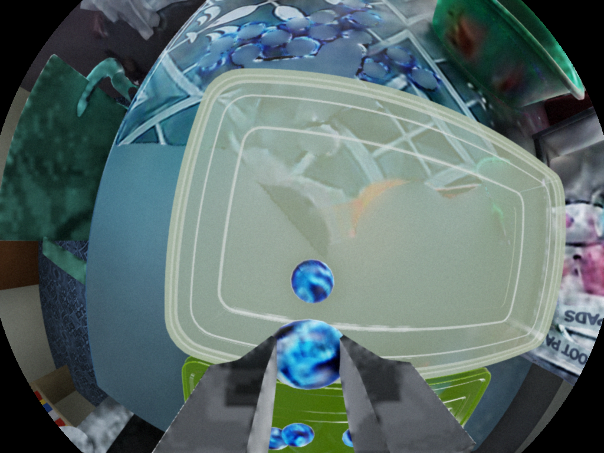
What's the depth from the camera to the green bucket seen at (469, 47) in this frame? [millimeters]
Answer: ~124 millimeters
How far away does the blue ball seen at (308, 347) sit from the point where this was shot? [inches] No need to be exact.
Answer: ~2 inches
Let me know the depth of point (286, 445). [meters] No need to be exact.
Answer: ~0.12 meters
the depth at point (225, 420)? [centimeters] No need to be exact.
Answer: ~2 centimeters
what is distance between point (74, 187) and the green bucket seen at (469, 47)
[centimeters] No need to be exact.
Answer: ~98 centimeters
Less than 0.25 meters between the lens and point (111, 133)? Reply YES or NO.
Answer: NO
